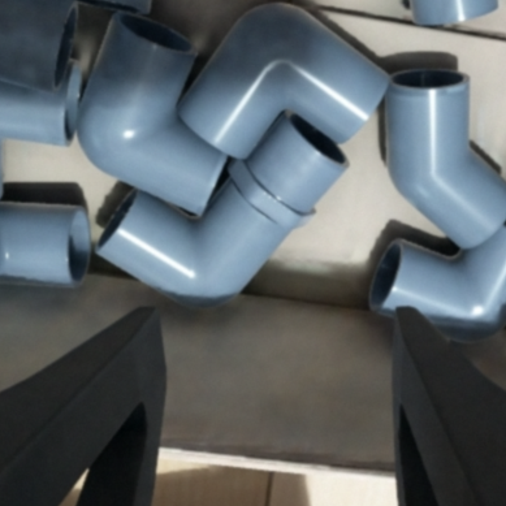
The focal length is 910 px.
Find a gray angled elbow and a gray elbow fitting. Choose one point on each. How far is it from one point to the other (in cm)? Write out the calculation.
Gray angled elbow: at (436, 134), depth ≈ 27.1 cm
Gray elbow fitting: at (242, 83), depth ≈ 26.0 cm
Offset in the image plane ≈ 5.8 cm
Depth offset = 27.1 − 26.0 = 1.1 cm
Distance = √(offset in the image plane² + depth offset²) = √(5.8² + 1.1²) = 5.9 cm
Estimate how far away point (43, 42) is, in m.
0.231
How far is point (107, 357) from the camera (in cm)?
10.5
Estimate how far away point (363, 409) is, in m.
0.263
